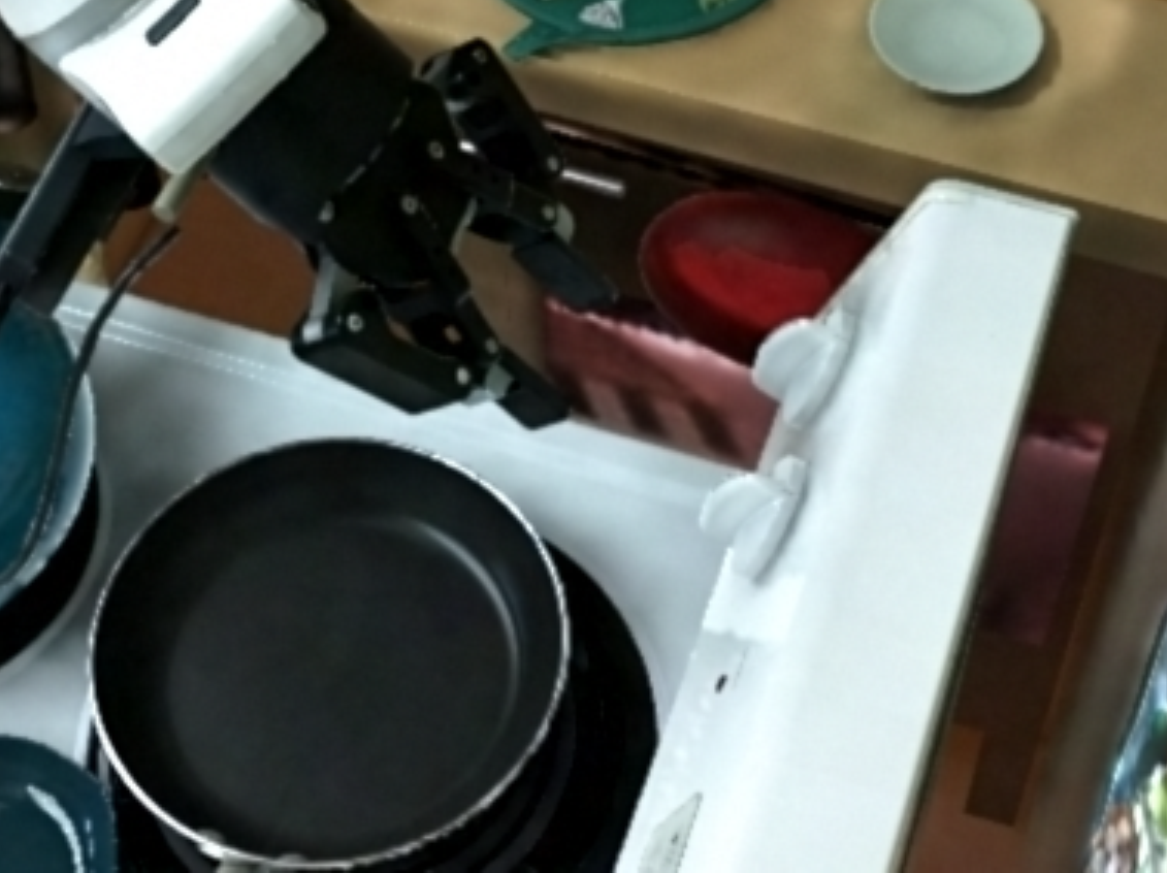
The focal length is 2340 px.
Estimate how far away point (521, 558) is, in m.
1.04
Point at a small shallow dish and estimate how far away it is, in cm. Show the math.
Position in the image: (958, 47)
Opposite edges: (870, 29), (1043, 29)
Apparent span = 1043 - 870 = 173 px
Real span ≈ 9.4 cm
Distance from the camera = focal length · real span / apparent span = 2340 · 9.4 / 173 = 127.1 cm
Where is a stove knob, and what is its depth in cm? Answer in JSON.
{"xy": [728, 509], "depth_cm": 87.0}
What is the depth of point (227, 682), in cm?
102.5
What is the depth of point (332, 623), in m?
1.04
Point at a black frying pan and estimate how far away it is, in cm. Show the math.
Position in the image: (280, 682)
Opposite edges: (112, 761), (544, 544)
Apparent span = √((544 - 112)² + (761 - 544)²) = 483 px
Real span ≈ 20.6 cm
Distance from the camera = focal length · real span / apparent span = 2340 · 20.6 / 483 = 99.8 cm
